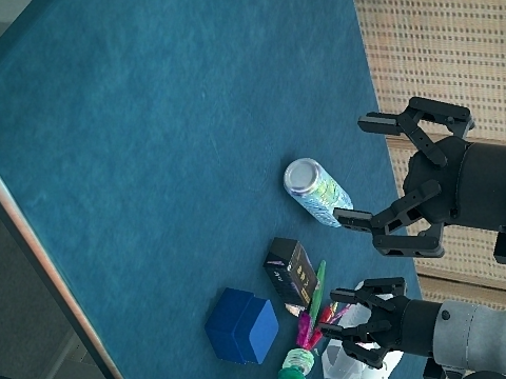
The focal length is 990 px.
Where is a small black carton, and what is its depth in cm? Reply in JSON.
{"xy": [298, 285], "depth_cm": 135.4}
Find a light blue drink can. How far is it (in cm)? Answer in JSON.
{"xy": [310, 193], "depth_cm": 132.3}
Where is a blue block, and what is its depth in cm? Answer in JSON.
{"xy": [241, 340], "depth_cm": 119.0}
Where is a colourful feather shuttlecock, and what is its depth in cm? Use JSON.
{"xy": [292, 364], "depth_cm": 142.1}
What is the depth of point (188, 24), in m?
1.083
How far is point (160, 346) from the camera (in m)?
1.117
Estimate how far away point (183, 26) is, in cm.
107.6
